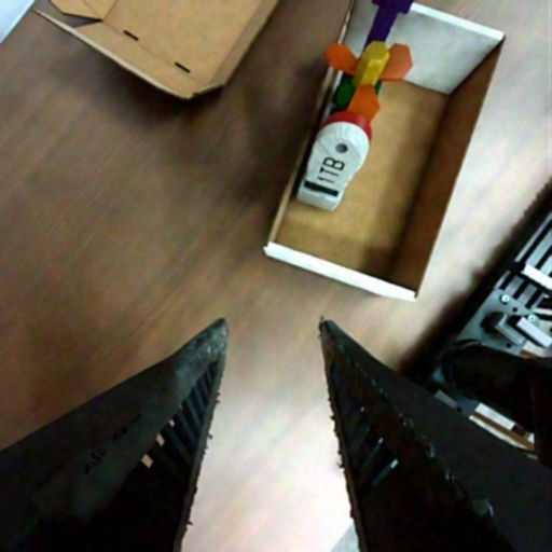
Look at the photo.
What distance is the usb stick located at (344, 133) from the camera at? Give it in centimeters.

Somewhere near 13.0 cm.

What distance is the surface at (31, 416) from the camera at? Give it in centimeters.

Somewhere near 24.4 cm.

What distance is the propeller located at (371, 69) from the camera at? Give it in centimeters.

Somewhere near 13.2 cm.

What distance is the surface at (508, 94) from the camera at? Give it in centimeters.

Somewhere near 24.6 cm.

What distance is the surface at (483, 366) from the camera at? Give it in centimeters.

Somewhere near 17.8 cm.

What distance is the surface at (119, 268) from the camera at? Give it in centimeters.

Somewhere near 24.6 cm.

